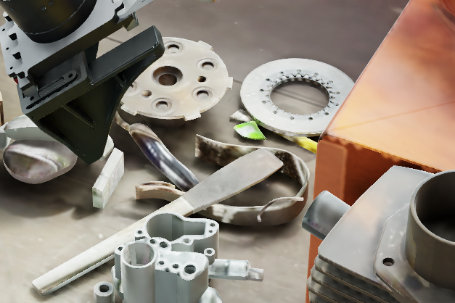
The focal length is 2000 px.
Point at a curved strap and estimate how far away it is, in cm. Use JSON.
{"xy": [242, 216], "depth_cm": 169.4}
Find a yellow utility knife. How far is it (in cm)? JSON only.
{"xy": [308, 144], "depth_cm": 176.8}
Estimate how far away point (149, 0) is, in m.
1.273
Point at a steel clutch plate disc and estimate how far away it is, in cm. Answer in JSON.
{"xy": [313, 69], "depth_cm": 184.0}
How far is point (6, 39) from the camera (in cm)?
133.0
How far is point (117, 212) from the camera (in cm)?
171.3
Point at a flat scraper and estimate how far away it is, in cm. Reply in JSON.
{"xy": [229, 179], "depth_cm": 170.7}
